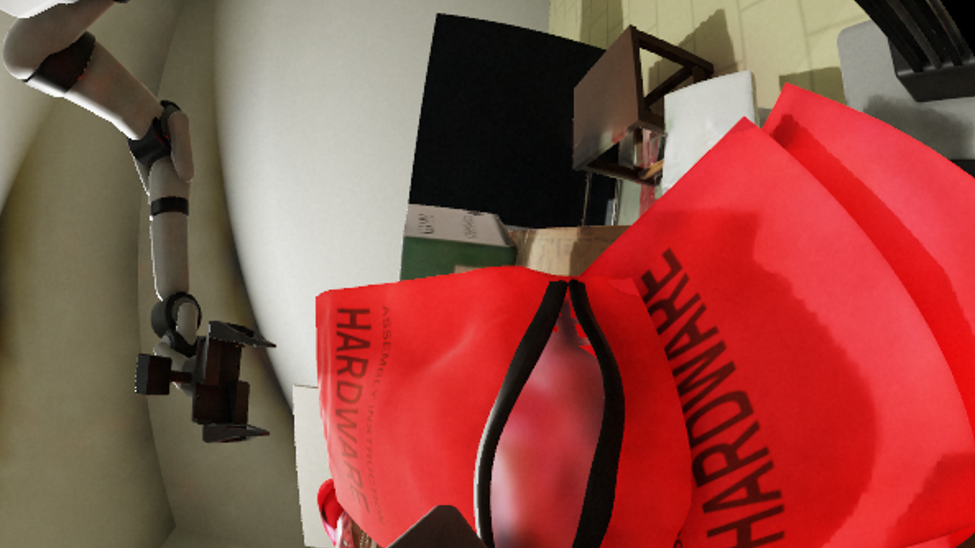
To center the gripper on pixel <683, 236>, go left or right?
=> right
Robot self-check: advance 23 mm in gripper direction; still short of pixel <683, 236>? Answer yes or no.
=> yes
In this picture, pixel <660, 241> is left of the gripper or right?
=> right
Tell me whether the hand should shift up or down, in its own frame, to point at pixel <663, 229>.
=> up
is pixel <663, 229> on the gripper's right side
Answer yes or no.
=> yes
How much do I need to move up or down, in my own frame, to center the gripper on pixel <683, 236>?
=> up: 65 mm
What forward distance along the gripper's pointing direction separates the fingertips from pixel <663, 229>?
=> 46 mm
